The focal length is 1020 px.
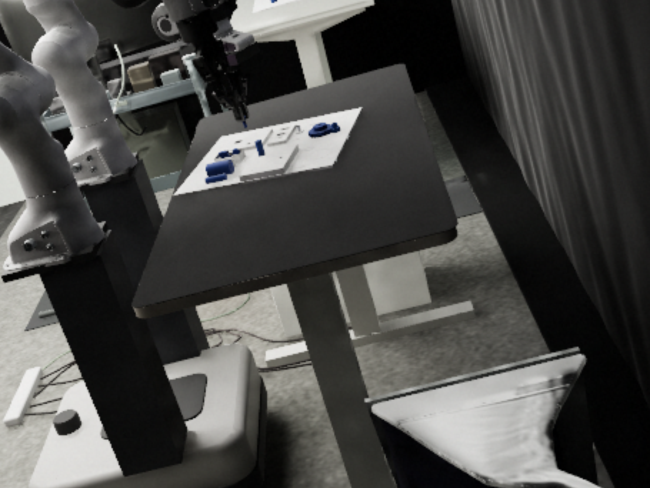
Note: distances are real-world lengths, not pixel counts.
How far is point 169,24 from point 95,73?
1439mm

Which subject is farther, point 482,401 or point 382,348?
point 382,348

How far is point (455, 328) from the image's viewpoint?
300.3 centimetres

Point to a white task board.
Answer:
(287,149)

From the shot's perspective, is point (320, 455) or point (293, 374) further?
point (293, 374)

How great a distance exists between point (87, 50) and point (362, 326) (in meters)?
1.139

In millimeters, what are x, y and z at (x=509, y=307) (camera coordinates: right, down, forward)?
(542, 187, 3033)

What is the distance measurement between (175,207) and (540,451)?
1.080 m

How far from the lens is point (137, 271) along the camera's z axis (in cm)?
267.3

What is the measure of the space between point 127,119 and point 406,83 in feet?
4.666

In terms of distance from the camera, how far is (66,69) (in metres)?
2.413

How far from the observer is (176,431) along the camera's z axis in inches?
92.14

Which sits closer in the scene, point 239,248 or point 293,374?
point 239,248

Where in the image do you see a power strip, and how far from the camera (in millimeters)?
(32, 374), 3407 millimeters

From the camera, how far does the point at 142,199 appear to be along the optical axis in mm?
2593

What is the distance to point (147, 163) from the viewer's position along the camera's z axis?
147.54 inches

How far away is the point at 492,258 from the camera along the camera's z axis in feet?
10.989

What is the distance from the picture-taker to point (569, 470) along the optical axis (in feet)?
5.806

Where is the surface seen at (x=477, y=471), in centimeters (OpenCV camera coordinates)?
(21.6, 32.3, 145.6)
